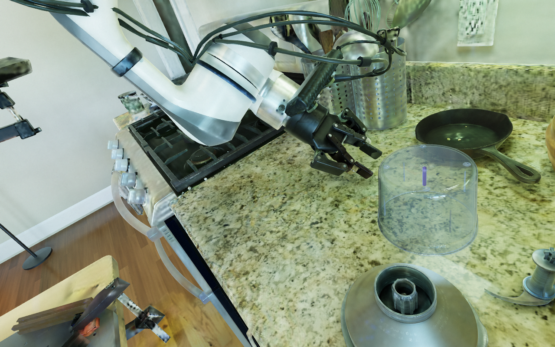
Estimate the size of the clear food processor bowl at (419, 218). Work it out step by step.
Physical span ≈ 15.7 cm
Edges: (427, 144), (427, 255)
Apparent span = 255 - 144 = 111 px
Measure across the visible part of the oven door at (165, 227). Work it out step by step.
Physical span ≈ 8.1 cm
Edges: (152, 242), (173, 219)
Apparent span = √((173 - 152)² + (242 - 219)²) = 31 px
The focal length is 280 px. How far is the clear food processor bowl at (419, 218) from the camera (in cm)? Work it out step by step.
Depth = focal length × physical span / apparent span = 280 × 15.7 / 111 = 39.6 cm
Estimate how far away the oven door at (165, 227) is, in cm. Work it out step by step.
Depth = focal length × physical span / apparent span = 280 × 8.1 / 31 = 73.2 cm
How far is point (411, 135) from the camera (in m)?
0.63
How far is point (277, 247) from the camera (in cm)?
47.6
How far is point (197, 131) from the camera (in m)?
0.39
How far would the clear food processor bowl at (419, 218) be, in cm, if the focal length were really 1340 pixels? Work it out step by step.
Depth = focal length × physical span / apparent span = 1340 × 15.7 / 111 = 189.5 cm
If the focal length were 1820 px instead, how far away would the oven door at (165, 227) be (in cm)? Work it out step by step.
Depth = focal length × physical span / apparent span = 1820 × 8.1 / 31 = 475.5 cm
